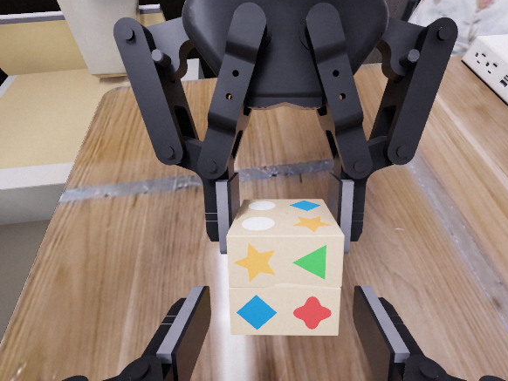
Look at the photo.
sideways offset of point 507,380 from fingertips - right 188 mm
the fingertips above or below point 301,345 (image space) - above
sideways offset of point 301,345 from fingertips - right 18 mm
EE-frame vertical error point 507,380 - down 121 mm
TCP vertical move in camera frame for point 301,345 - down
